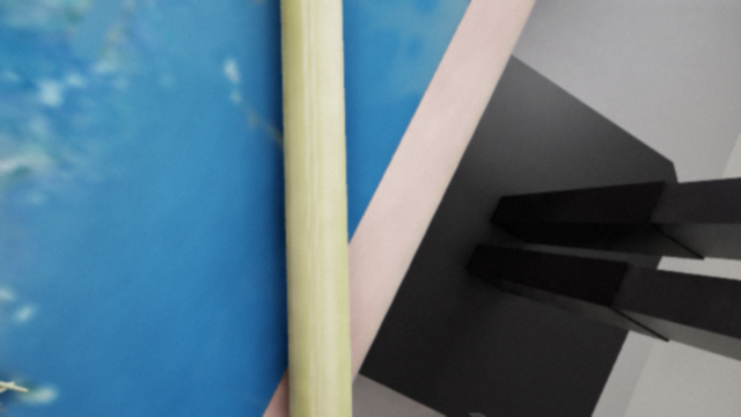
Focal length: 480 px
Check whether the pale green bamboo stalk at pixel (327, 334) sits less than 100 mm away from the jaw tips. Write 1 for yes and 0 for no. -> 1
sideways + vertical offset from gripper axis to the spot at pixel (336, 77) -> left 8 mm / up 70 mm
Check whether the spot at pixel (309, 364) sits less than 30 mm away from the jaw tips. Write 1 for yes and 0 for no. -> 0
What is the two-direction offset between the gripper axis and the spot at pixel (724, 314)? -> right 276 mm / down 117 mm
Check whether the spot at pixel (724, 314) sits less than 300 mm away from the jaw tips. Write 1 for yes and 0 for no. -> 0
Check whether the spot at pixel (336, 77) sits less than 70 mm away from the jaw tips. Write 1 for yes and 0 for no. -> 0
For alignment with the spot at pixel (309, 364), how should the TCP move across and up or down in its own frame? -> left 17 mm / down 18 mm
